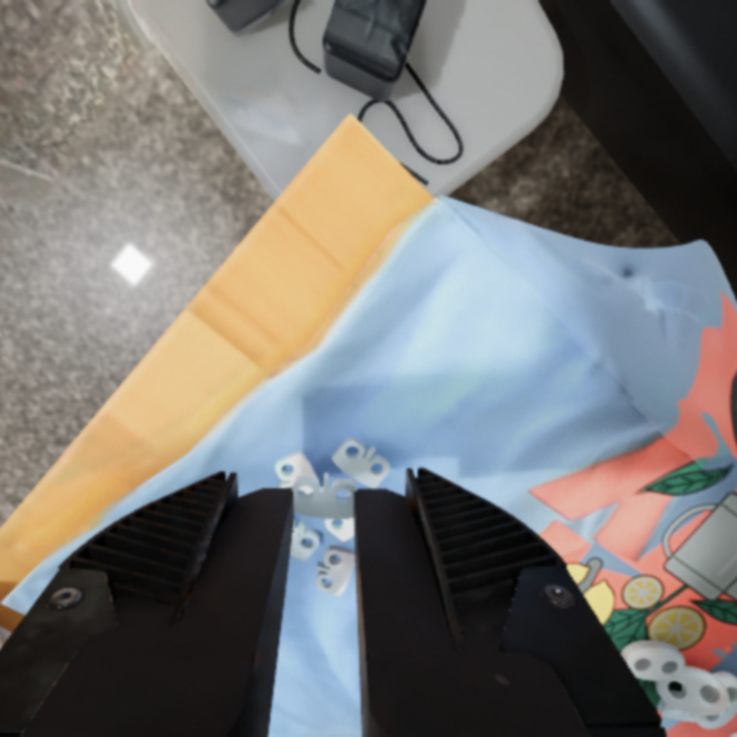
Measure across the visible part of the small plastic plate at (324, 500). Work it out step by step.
Physical size: about 1.3 cm
Edge pixels: (324, 472), (324, 518)
Size in pixels = 518 - 472 = 46 px
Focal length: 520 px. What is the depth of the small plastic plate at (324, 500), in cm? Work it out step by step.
Distance = focal length * physical size / size in pixels = 520 * 1.3 / 46 = 14.7 cm
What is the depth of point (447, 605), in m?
0.085
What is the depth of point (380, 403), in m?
0.164
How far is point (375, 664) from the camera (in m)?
0.074
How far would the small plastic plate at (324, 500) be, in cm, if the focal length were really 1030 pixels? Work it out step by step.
Distance = focal length * physical size / size in pixels = 1030 * 1.3 / 46 = 29.1 cm
